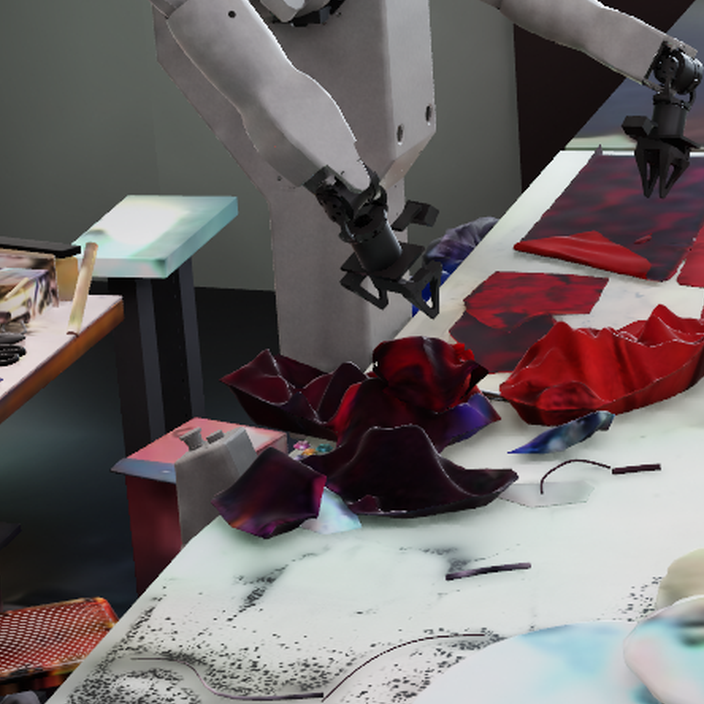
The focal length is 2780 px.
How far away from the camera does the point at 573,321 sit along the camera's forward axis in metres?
4.292

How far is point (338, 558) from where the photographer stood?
136.27 inches

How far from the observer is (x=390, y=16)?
13.423 ft

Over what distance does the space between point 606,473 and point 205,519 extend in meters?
1.040

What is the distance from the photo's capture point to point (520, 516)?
3.553m

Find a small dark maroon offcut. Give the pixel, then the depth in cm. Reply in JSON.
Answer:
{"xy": [267, 505], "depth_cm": 356.6}

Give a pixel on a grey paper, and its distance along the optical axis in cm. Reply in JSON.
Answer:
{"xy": [527, 495], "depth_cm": 360.6}

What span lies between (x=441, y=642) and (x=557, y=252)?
1488 millimetres

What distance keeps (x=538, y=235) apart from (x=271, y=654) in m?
1.663

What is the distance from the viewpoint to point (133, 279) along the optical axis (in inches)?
209.43

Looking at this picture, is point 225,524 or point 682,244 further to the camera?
point 682,244

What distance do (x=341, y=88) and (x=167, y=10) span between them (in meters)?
0.607

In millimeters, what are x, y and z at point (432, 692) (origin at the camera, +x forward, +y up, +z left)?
(3064, -375, -88)

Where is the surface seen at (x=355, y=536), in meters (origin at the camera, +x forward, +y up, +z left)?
(3.526, -0.235, -0.005)

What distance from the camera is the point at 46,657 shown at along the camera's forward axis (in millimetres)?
4231

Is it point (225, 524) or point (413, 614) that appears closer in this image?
point (413, 614)

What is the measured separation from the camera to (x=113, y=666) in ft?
10.514

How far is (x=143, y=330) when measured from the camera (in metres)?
5.364

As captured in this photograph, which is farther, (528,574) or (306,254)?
(306,254)
